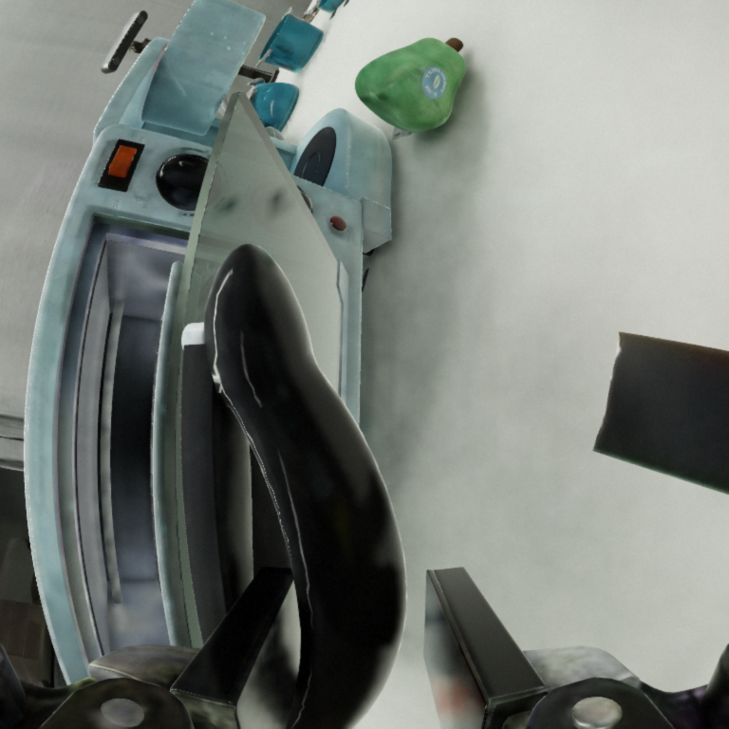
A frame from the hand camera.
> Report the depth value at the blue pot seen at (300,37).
The z-distance from the camera to the blue pot seen at (300,37) is 449 millimeters.
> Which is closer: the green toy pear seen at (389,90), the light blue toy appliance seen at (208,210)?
Of the light blue toy appliance seen at (208,210) and the green toy pear seen at (389,90), the one nearer the lens is the light blue toy appliance.
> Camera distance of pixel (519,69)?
The range from the camera to pixel (519,69) is 162 millimeters.
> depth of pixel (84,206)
The distance between the lens and pixel (84,206) is 121 millimeters.
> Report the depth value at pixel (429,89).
Pixel (429,89) appears at a camera distance of 180 millimeters.
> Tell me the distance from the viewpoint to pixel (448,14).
The distance between the camera and pixel (448,14) comes out to 216 millimeters.
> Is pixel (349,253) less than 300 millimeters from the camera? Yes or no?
yes
